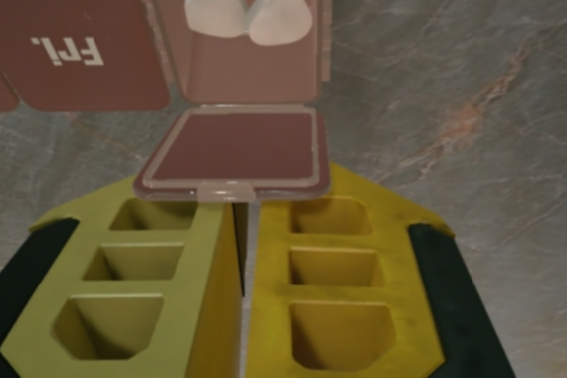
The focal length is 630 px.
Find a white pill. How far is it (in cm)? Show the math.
Position in the image: (208, 11)
Edge pixels: (185, 7), (247, 7)
Apparent span = 247 - 185 = 62 px
Physical span ≈ 1.2 cm
Distance from the camera = focal length × physical span / apparent span = 630 × 1.2 / 62 = 12.2 cm
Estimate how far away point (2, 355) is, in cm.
6.4
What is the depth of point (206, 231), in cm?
8.2
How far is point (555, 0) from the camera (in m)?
0.13
